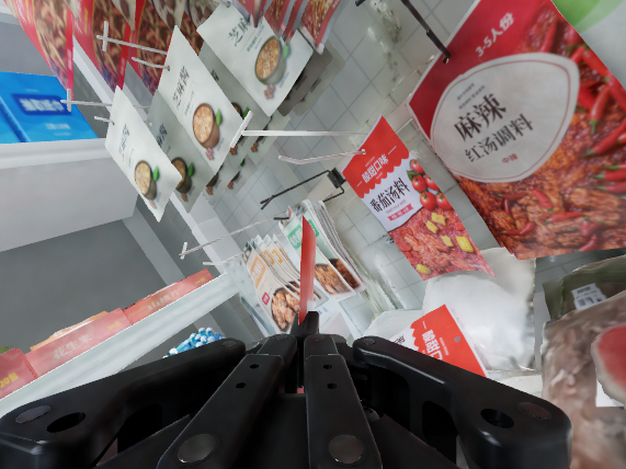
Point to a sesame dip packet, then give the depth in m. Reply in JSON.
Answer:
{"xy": [198, 111], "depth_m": 0.391}

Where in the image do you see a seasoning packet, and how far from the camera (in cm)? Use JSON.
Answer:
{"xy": [268, 286], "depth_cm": 44.3}

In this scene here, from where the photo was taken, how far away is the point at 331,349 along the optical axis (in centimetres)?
9.0

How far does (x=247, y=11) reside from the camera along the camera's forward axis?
0.238 metres

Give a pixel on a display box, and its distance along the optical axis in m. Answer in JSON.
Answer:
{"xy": [69, 347], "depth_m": 0.453}

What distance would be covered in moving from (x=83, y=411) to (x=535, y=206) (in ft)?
1.086

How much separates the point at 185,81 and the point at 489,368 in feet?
1.784

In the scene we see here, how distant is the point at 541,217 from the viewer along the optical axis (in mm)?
243

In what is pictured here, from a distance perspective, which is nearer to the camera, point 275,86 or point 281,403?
point 281,403

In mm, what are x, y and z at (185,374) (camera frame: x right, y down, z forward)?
(-39, 43, 81)

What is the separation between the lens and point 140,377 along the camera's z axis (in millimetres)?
74

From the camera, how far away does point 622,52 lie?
0.522 feet

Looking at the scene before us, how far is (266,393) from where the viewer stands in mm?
62

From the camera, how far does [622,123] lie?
0.167 meters

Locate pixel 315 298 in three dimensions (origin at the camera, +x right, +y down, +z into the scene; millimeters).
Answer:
(6, 108, 438)

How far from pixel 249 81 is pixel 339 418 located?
1.438ft

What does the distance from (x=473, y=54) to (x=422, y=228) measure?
0.204m

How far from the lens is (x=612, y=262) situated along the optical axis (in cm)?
31.1

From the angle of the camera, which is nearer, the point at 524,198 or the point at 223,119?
the point at 524,198

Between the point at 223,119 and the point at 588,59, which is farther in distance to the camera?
the point at 223,119
